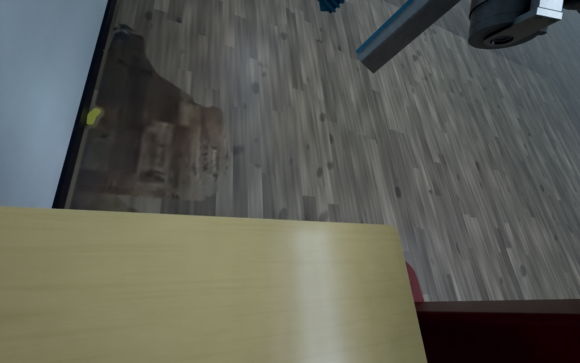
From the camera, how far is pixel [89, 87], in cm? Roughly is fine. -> 100 centimeters.
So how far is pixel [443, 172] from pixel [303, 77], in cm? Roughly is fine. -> 108 centimeters.
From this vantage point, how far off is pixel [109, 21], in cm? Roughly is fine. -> 117 centimeters.
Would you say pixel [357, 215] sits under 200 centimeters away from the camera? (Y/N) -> Y.
